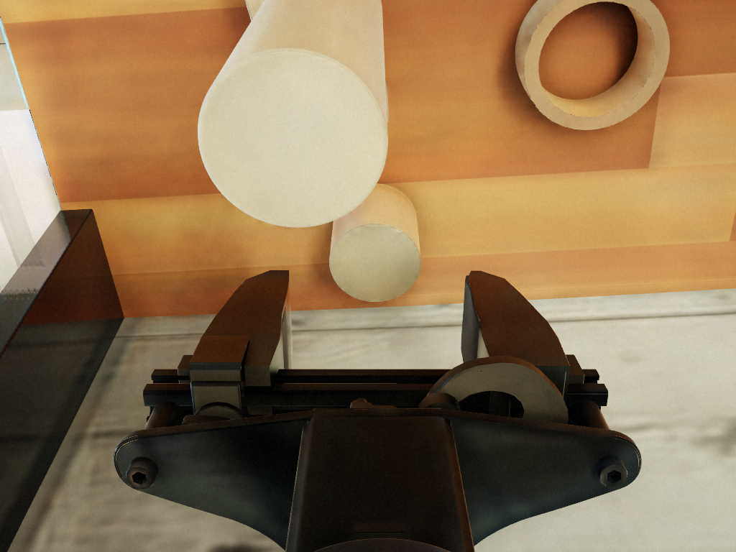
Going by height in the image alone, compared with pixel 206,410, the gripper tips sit higher.
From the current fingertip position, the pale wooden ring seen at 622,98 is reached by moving 7 cm to the right, 5 cm up and 4 cm forward.
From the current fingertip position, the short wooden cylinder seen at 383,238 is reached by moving 0 cm to the right, 1 cm up and 3 cm forward.
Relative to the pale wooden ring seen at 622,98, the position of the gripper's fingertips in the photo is lower.
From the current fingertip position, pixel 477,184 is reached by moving 3 cm to the right, 2 cm up and 6 cm forward.
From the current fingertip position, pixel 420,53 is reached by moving 1 cm to the right, 6 cm up and 5 cm forward.
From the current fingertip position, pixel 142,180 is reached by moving 8 cm to the left, 2 cm up and 6 cm forward.
